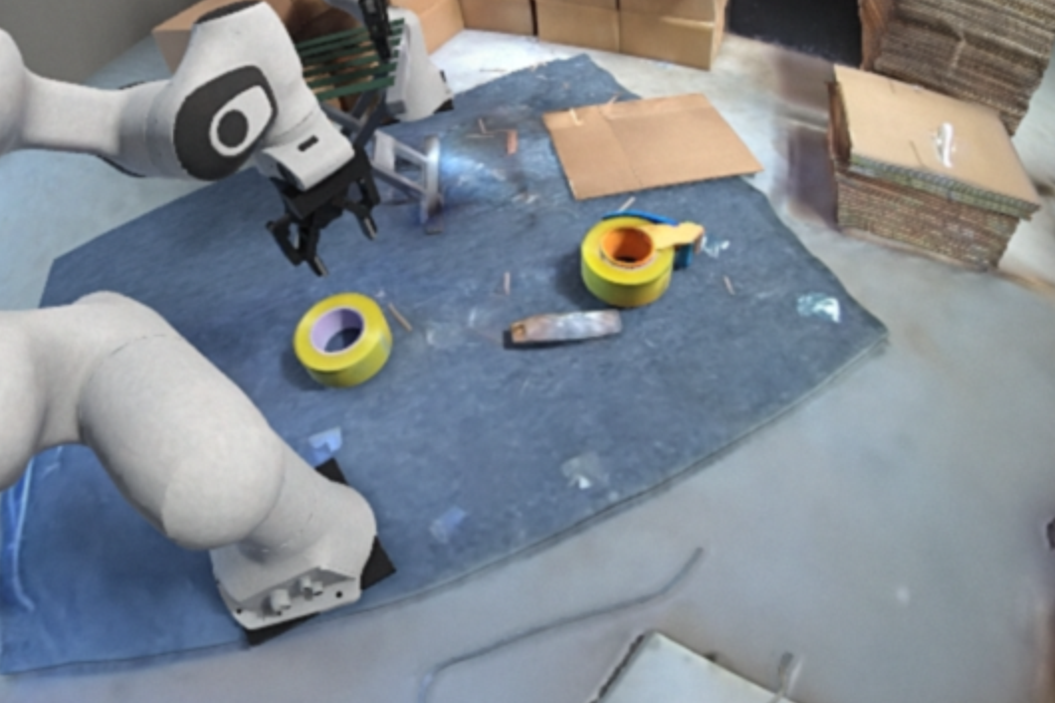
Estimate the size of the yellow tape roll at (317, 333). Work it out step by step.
True size ≈ 12.9 cm
Opposite edges: (300, 362), (383, 320)
Size in the image = √((383 − 300)² + (362 − 320)²) = 93 px
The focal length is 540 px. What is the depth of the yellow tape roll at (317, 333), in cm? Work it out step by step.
Distance from the camera = focal length × true size / size in the image = 540 × 12.9 / 93 = 74.9 cm
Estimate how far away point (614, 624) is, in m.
0.487
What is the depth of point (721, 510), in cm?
54.1
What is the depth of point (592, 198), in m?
0.885
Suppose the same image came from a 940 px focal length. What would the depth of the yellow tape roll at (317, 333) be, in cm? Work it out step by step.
Distance from the camera = focal length × true size / size in the image = 940 × 12.9 / 93 = 130.4 cm
